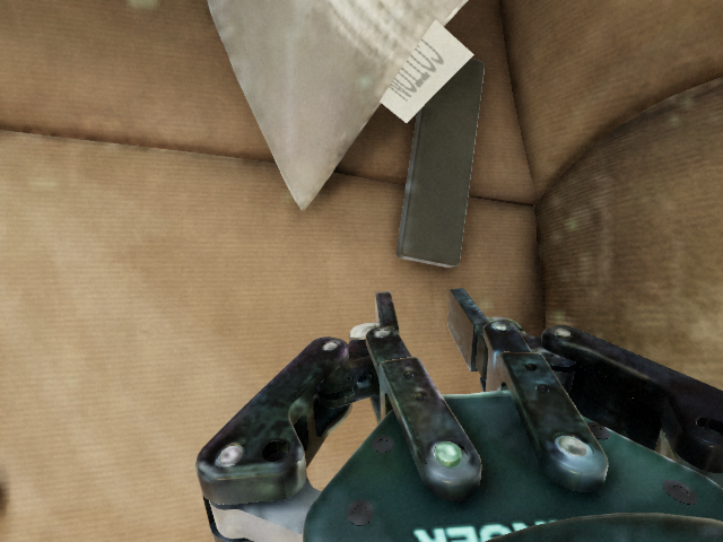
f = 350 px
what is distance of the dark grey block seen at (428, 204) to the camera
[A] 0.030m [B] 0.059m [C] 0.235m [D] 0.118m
[C] 0.235m

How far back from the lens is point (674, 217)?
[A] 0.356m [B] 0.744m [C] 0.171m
[C] 0.171m

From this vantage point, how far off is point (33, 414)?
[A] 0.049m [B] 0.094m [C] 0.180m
[C] 0.180m

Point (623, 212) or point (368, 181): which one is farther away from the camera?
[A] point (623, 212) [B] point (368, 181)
[B] point (368, 181)

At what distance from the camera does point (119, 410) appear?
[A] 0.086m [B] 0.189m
[B] 0.189m

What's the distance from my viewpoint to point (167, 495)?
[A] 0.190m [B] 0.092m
[A] 0.190m

